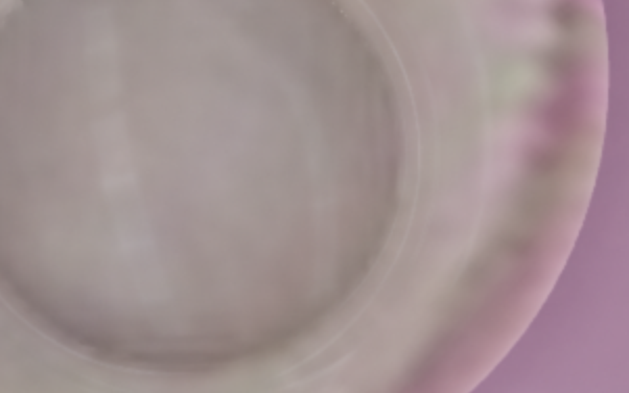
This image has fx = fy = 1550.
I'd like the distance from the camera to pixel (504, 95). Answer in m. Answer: 0.178 m
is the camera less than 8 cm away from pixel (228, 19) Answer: Nope
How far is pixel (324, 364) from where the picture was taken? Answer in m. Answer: 0.182 m
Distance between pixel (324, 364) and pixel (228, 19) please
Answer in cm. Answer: 4.2 cm
